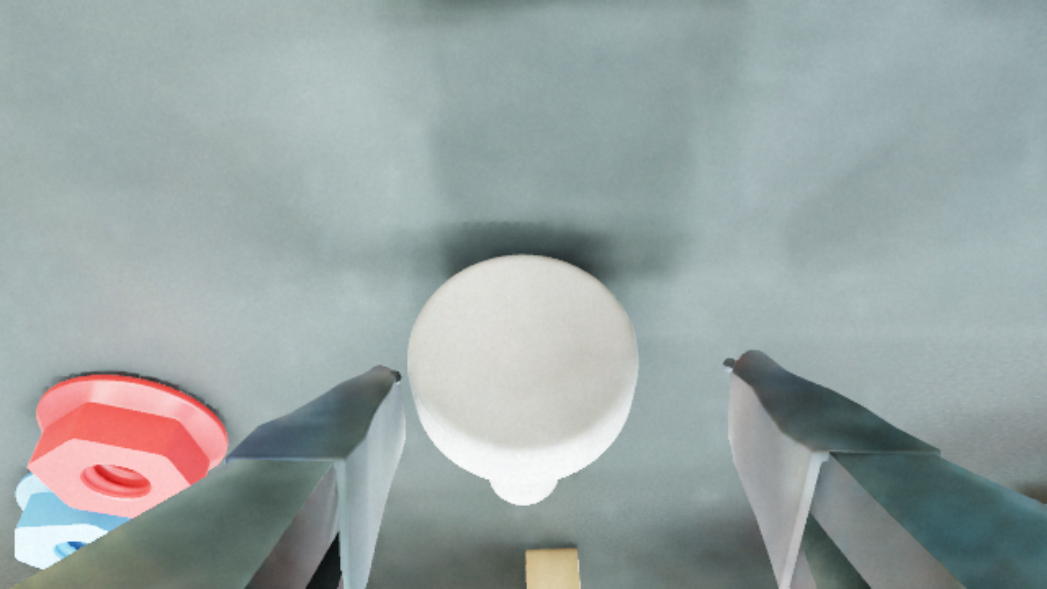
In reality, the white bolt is thirty-four millimetres wide.
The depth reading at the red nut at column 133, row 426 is one hundred fifty millimetres.
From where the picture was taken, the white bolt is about one hundred sixteen millimetres away.
